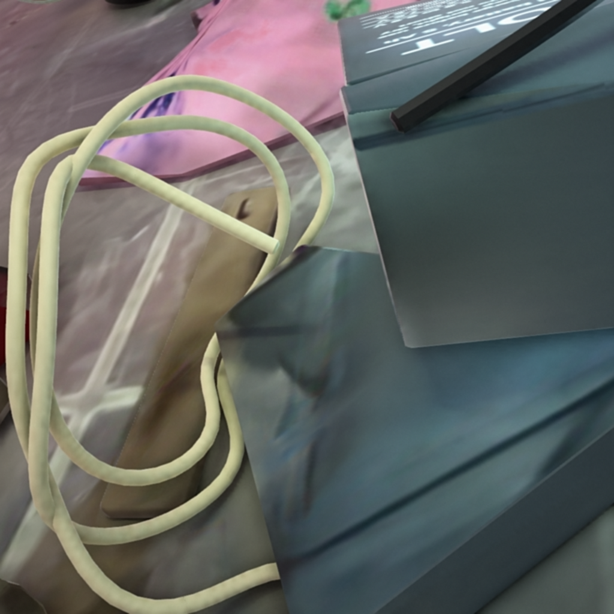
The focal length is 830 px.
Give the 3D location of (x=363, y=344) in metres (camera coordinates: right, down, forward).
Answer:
(0.012, 0.008, 0.180)

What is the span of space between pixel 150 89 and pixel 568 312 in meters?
0.10

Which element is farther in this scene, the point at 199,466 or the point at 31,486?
the point at 199,466

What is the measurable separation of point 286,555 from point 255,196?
0.15 m

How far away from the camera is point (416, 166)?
12.3 cm

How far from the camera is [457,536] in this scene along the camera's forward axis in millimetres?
138

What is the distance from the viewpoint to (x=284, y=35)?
0.31 m

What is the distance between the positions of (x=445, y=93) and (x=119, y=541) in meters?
0.11

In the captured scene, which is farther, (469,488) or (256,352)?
(256,352)

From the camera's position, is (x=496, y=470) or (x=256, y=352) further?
(x=256, y=352)

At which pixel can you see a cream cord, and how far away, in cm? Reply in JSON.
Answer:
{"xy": [43, 400], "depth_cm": 14.9}

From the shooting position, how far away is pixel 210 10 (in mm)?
384

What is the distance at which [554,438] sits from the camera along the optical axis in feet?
0.47

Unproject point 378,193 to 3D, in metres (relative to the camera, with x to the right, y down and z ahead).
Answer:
(0.011, -0.017, 0.126)

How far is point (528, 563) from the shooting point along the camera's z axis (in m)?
0.15

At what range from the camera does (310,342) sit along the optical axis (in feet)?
0.61

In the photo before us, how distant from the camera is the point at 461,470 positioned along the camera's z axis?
0.483 feet

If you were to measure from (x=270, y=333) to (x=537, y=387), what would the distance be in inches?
2.62
